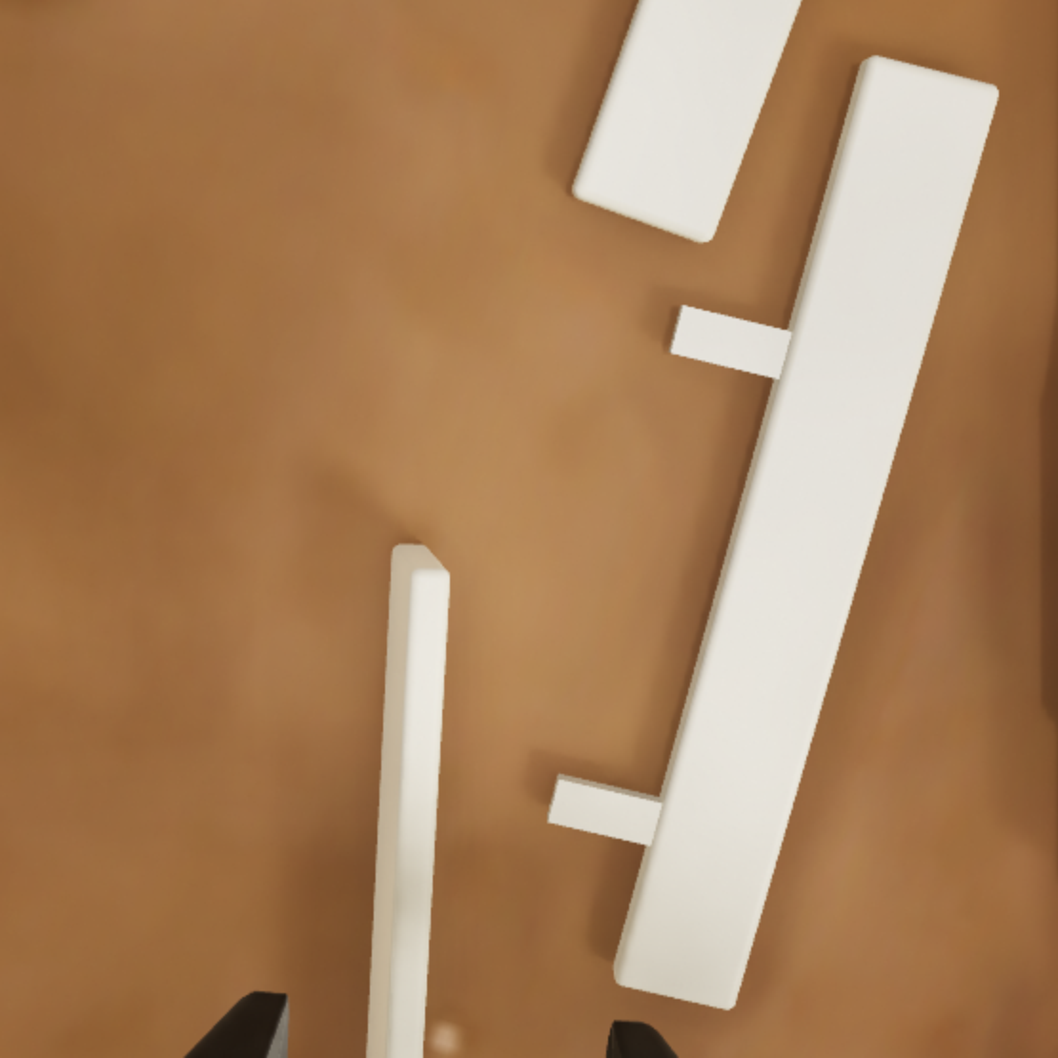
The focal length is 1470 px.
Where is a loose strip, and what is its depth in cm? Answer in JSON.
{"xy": [666, 100], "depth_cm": 12.3}
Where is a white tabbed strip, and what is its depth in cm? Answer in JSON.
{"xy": [935, 161], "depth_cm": 12.4}
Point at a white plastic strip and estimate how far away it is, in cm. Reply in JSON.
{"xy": [418, 715], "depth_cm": 12.3}
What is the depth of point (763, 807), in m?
0.133
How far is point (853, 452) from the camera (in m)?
0.128
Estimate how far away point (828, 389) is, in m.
0.127
